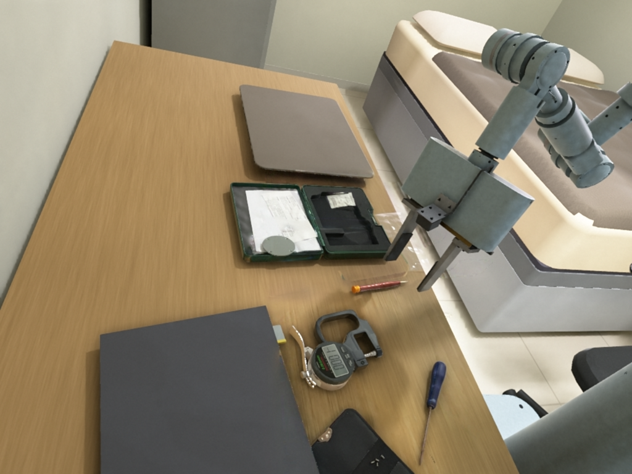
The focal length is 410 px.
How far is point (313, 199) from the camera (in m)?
0.767
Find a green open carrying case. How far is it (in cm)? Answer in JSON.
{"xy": [361, 228], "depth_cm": 74.6}
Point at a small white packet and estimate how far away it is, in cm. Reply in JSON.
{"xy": [349, 199], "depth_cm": 78.0}
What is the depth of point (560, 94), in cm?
56.5
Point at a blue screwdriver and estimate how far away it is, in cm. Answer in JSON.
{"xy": [432, 402], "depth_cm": 52.1}
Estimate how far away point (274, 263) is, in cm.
63.5
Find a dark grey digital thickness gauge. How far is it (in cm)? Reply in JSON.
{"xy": [338, 363], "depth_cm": 51.0}
